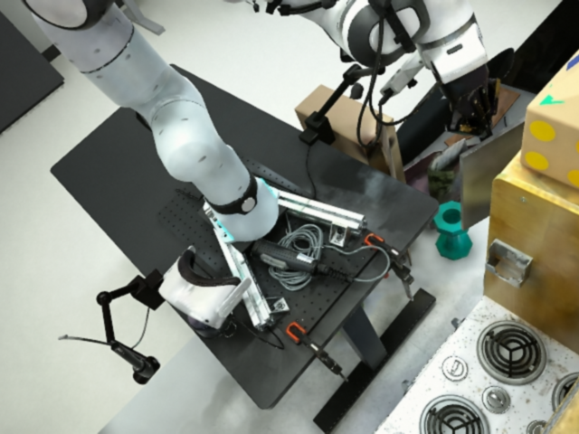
farther-by point (530, 83) vs the grey cable located at (308, 231): 93 centimeters
measured depth of the white vr headset located at (199, 296): 89 centimeters
depth at point (163, 223): 126 centimeters
